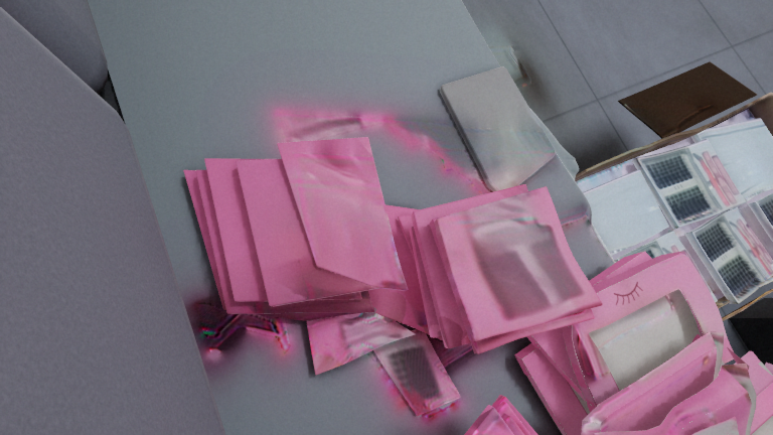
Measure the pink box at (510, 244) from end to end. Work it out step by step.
Real size ≈ 16.0 cm
Edge pixels: (496, 200), (536, 326)
Apparent size = √((536 - 496)² + (326 - 200)²) = 132 px
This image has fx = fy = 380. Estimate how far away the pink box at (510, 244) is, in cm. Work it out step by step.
Depth = focal length · real size / apparent size = 380 · 16.0 / 132 = 46.1 cm
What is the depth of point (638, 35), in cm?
134.1
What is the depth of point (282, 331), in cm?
55.2
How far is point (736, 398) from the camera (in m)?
0.459
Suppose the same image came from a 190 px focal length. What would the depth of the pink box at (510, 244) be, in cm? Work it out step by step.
Depth = focal length · real size / apparent size = 190 · 16.0 / 132 = 23.0 cm
